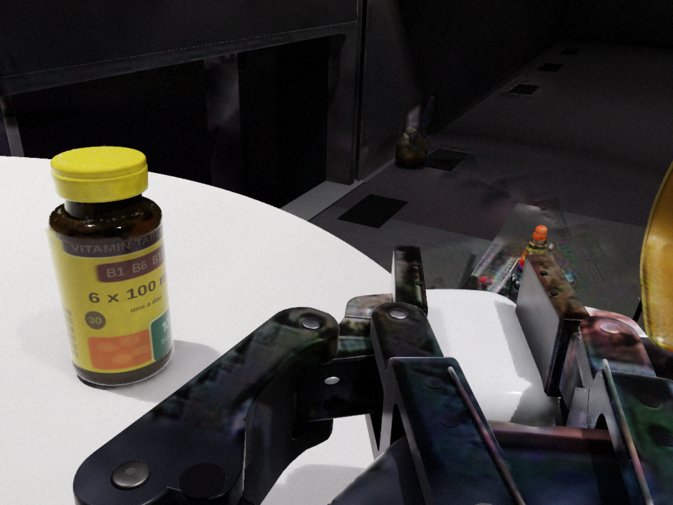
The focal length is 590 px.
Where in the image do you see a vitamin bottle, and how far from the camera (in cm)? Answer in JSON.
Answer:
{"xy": [123, 293], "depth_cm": 26.4}

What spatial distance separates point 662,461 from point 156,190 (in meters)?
0.522

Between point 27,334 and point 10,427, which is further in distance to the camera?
point 27,334

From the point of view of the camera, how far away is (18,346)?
1.023 feet

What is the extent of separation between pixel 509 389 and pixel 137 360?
0.198 metres

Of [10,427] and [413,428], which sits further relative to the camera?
[10,427]

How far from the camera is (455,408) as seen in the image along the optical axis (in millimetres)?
90

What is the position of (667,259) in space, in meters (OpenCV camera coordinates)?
(0.601, 0.013, 1.072)

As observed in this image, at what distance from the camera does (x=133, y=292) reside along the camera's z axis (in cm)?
26.7

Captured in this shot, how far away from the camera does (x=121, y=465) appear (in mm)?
81

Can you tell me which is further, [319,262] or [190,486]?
[319,262]

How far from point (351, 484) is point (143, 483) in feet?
0.094

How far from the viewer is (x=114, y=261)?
0.257 meters

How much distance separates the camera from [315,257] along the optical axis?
429 millimetres

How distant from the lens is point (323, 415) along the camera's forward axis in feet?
0.400

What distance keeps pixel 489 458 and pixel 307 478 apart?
0.172 metres

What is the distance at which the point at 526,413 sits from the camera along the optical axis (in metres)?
0.135

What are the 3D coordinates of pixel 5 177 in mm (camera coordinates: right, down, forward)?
(-317, -71, 565)
